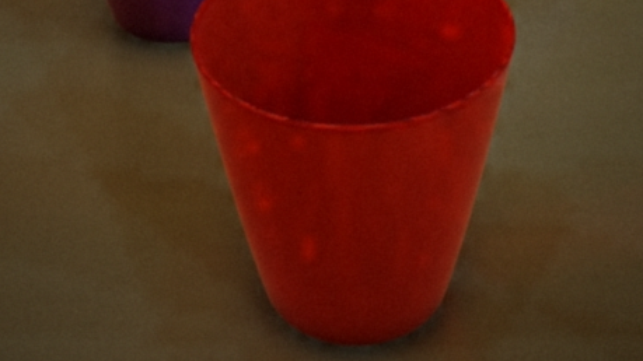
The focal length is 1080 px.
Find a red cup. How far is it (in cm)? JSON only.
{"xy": [348, 177], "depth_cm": 23.5}
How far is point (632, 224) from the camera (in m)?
0.322
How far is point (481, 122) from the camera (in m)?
0.242
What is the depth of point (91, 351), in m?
0.290
